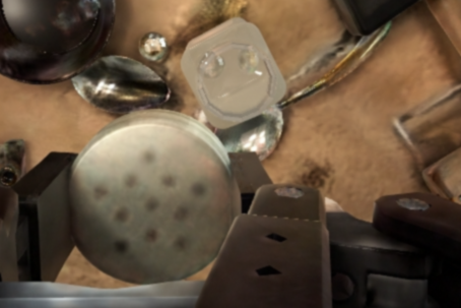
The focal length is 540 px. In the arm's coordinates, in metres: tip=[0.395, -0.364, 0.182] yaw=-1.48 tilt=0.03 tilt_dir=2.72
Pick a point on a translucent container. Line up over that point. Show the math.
Translucent container: at (237, 79)
Where the gripper would land: (180, 80)
Error right in the picture ≈ 0.029 m
Error up in the picture ≈ 0.013 m
Picture right, in the arm's axes = (cos(yaw), sin(yaw)) = (cos(-1.48), sin(-1.48)) = (0.091, -0.996)
Picture up, in the arm's axes = (-sin(yaw), cos(yaw)) = (0.996, 0.091)
Move = error right * picture right + error up * picture up = 0.029 * (0.091, -0.996) + 0.013 * (0.996, 0.091) = (0.016, -0.028) m
Target = tip + move = (0.395, -0.364) + (0.016, -0.028) = (0.411, -0.392) m
Distance to move = sqrt(0.016^2 + (-0.028)^2) = 0.032 m
Already lined up (within 0.02 m)? 0.032 >= 0.02, so no
